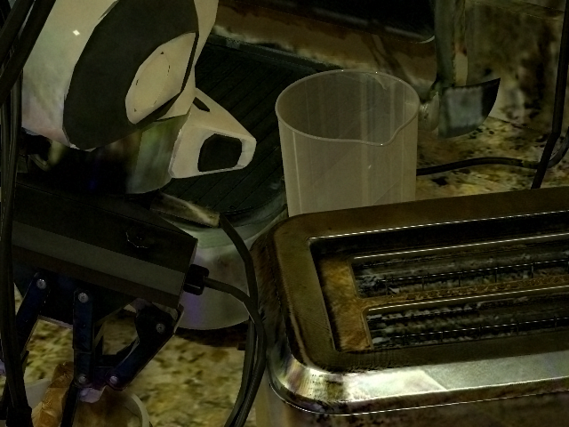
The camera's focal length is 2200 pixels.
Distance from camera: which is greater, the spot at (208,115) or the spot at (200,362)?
The spot at (200,362), by depth.
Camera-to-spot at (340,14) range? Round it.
Looks like 1.7 m.
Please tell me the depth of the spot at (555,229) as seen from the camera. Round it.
Close to 1.3 m.
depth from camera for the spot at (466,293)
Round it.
It's 1.2 m away.
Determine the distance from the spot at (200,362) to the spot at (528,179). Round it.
0.3 m
